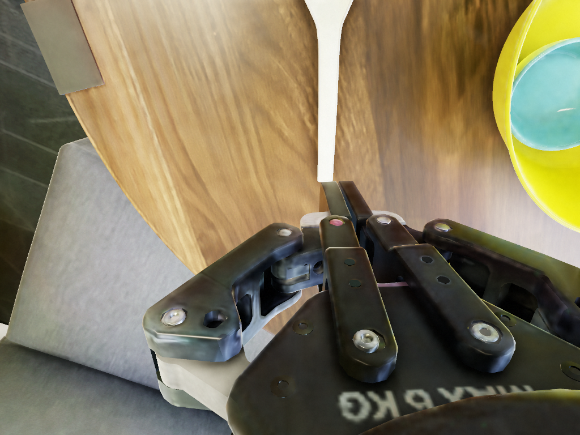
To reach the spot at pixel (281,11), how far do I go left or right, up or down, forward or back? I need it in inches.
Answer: Left: 0.8in, up: 3.2in, forward: 3.6in
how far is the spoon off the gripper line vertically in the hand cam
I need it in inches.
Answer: Up: 3.0in
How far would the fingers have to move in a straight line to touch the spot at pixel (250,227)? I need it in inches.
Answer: Approx. 4.1in
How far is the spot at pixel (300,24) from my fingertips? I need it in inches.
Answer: Approx. 4.6in
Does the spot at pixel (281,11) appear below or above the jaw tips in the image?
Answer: Above
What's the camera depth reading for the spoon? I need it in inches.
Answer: Approx. 8.3in
